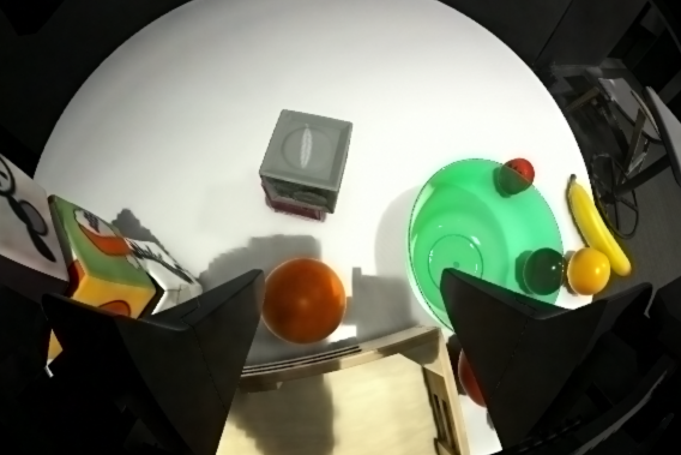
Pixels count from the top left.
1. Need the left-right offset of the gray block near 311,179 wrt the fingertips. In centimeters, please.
Left by 2.3 centimeters.
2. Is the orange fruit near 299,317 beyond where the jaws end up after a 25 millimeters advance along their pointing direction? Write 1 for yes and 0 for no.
1
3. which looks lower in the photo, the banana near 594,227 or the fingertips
The fingertips.
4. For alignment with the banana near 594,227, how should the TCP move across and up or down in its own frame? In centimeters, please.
Right by 33.6 centimeters, down by 3.2 centimeters.
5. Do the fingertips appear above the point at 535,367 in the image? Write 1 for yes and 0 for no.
1.
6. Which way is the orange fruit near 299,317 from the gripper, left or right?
Left.
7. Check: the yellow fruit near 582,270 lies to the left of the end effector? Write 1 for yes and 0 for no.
0
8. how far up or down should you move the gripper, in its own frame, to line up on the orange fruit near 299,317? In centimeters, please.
Down by 6.3 centimeters.
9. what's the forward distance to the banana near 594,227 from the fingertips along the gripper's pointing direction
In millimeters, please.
136 millimeters.
